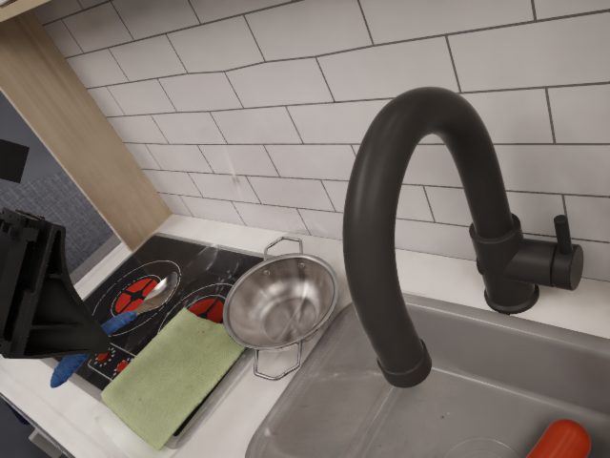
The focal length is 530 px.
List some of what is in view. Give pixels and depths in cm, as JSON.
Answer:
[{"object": "spoon", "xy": [157, 292], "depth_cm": 49.2}, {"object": "green cloth", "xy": [137, 401], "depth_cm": 43.6}, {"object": "tap lever", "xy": [562, 277], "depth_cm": 31.9}, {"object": "silver metal cookware", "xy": [285, 293], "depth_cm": 46.6}]

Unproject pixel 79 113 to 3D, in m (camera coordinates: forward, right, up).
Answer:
(0.593, -0.252, 0.130)

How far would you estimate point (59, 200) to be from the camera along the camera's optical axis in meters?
0.709

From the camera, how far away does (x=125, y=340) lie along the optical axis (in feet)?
1.697

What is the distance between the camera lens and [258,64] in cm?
40.5

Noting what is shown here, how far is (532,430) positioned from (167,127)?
0.429 m

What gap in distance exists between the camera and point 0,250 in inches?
14.80

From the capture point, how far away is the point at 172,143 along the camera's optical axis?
22.32 inches

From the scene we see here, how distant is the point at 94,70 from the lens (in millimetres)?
555

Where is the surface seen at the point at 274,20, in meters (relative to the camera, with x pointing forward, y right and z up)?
(0.366, -0.021, 0.144)

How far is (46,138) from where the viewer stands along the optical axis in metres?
0.572

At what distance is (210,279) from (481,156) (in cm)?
32.4

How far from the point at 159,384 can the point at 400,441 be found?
0.655 ft

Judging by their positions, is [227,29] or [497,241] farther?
[227,29]

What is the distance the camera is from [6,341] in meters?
0.365

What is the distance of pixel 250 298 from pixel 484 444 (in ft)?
0.706

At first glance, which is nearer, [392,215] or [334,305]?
[392,215]

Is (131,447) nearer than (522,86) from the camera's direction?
No
